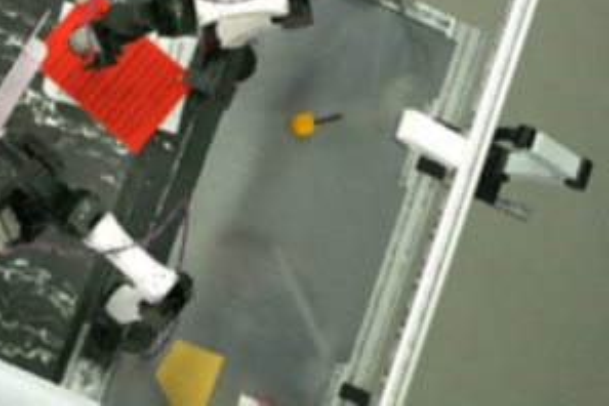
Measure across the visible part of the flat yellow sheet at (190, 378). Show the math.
True span: about 11.6 cm
Edge pixels: (160, 367), (213, 386)
Apparent span = sqrt((213 - 160)^2 + (386 - 367)^2) = 56 px
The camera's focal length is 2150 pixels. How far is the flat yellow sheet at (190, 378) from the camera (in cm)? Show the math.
Distance = focal length * true span / apparent span = 2150 * 11.6 / 56 = 445.4 cm
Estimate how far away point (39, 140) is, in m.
4.322
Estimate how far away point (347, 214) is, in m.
4.540
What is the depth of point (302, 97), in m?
4.580
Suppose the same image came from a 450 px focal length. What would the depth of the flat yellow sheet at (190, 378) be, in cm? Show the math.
Distance = focal length * true span / apparent span = 450 * 11.6 / 56 = 93.2 cm
